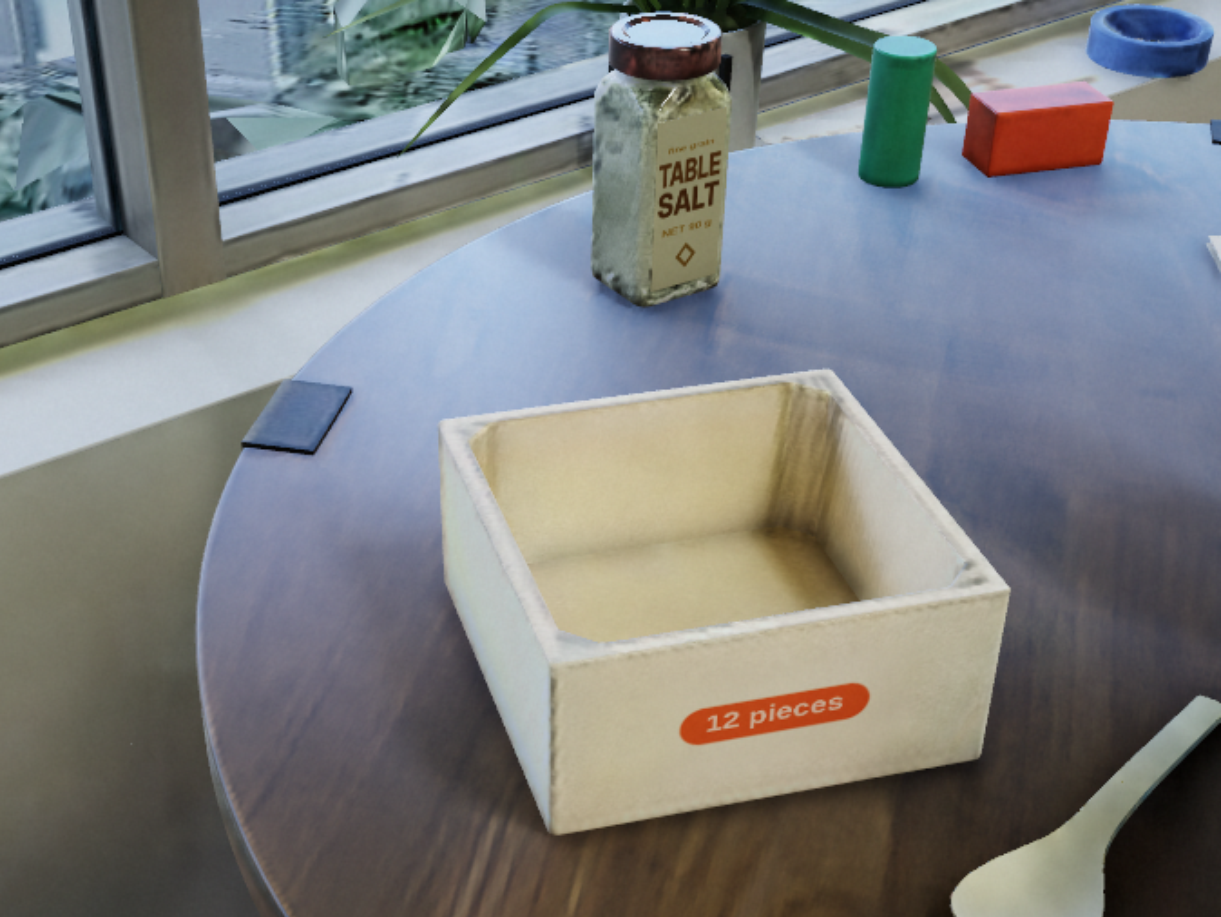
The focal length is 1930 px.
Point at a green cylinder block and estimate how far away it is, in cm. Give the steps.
Position in the image: (897, 135)
Edge pixels: (888, 188), (906, 36)
Span in the image = sqrt((906 - 888)^2 + (188 - 36)^2) = 153 px
Physical span: about 6.7 cm
Distance = focal length * physical span / span in the image = 1930 * 6.7 / 153 = 84.5 cm
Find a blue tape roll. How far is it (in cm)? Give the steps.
Position in the image: (1196, 35)
Edge pixels: (1088, 29), (1210, 52)
Span in the image = sqrt((1210 - 1088)^2 + (52 - 29)^2) = 124 px
Physical span: about 9.7 cm
Distance = focal length * physical span / span in the image = 1930 * 9.7 / 124 = 151.0 cm
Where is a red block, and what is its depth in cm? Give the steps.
Position in the image: (1058, 122)
Edge pixels: (964, 136), (1110, 121)
Span in the image = sqrt((1110 - 964)^2 + (136 - 121)^2) = 147 px
Physical span: about 6.7 cm
Distance = focal length * physical span / span in the image = 1930 * 6.7 / 147 = 88.0 cm
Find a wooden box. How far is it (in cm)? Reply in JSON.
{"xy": [674, 662], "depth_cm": 51.3}
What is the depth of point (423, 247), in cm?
130.3
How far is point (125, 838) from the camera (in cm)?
127.9
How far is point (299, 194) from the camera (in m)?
1.301
